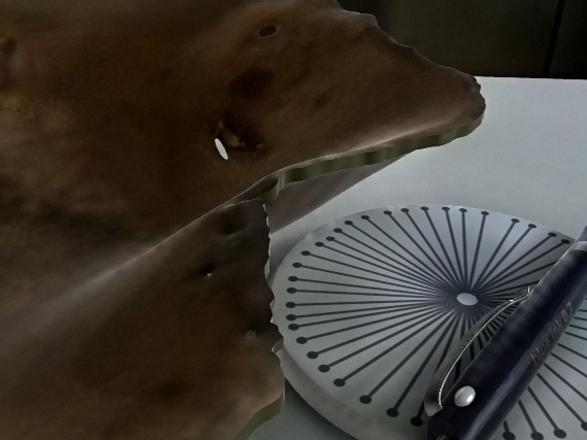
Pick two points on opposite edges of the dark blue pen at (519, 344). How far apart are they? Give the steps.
True size: about 1.6 cm
Edges: (480, 318), (544, 361)
Apparent size = sqrt((544 - 480)^2 + (361 - 318)^2) = 77 px
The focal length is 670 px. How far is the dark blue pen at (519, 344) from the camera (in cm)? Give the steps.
Depth = focal length * true size / apparent size = 670 * 1.6 / 77 = 13.9 cm
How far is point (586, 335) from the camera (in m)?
0.16
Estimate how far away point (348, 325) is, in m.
0.16
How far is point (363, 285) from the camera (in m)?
0.17
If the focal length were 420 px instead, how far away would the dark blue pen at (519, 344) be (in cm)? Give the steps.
Depth = focal length * true size / apparent size = 420 * 1.6 / 77 = 8.7 cm
